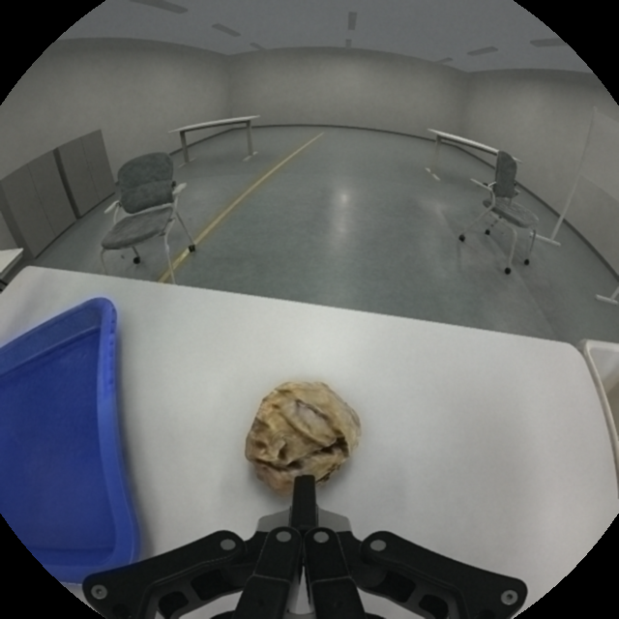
Between the chair at 143,184 and the spot at 43,274, the distance is 145.1 cm.
Relative to the camera, the chair at 143,184 sits at a depth of 138.0 cm.
The distance separating the spot at 159,283 and the spot at 96,317 is roughly 9.6 cm.
